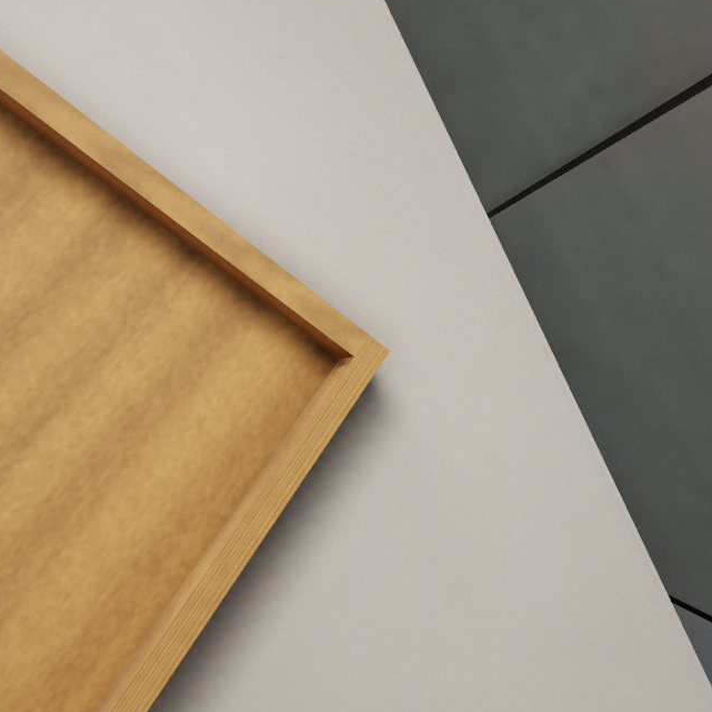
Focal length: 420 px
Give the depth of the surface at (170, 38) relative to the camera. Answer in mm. 136 mm
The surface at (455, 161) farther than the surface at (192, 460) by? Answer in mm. 42 mm
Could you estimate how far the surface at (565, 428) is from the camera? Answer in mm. 174 mm
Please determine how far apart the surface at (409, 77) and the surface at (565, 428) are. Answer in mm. 150 mm
